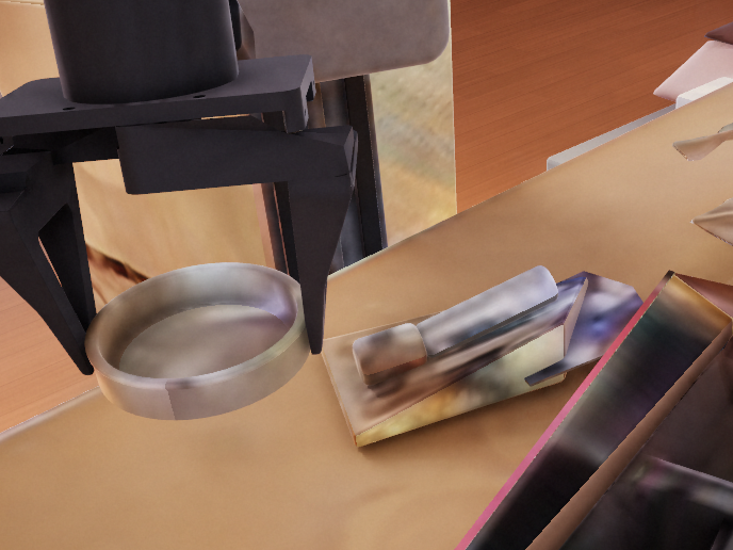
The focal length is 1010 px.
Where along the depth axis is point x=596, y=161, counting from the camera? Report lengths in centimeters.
79.7 centimetres.

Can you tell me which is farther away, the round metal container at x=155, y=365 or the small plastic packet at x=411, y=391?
The small plastic packet.

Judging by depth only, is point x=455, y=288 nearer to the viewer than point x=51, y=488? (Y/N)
N.

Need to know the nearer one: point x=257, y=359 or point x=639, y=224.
Point x=257, y=359.

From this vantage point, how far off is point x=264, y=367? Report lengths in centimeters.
34.8 centimetres.

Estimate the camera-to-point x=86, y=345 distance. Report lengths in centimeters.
36.4 centimetres.

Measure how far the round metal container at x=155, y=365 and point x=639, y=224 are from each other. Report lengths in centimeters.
42.3 centimetres.

